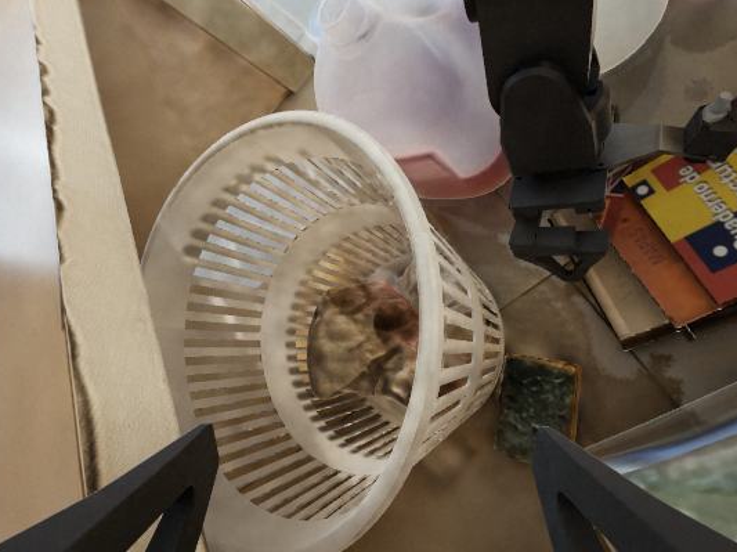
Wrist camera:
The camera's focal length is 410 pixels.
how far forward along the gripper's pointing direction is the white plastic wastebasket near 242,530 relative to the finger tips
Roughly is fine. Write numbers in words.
Four inches.
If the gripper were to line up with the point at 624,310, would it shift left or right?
Right.
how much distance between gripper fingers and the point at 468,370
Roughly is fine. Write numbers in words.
Seven inches.
